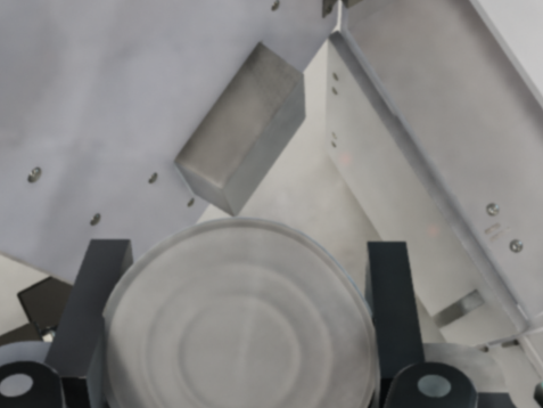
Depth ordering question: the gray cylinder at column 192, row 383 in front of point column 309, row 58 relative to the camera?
yes
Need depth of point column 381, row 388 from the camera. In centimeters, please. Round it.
13 centimeters
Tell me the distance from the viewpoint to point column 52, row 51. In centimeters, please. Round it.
31 centimeters
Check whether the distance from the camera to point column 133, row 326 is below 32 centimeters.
yes
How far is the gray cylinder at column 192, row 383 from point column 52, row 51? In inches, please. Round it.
8 inches
